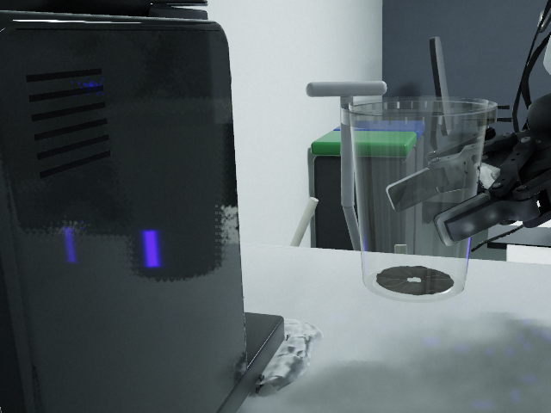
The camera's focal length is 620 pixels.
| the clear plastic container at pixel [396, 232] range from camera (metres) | 0.407 |
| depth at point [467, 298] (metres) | 0.550 |
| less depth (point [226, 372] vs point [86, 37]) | point [86, 37] |
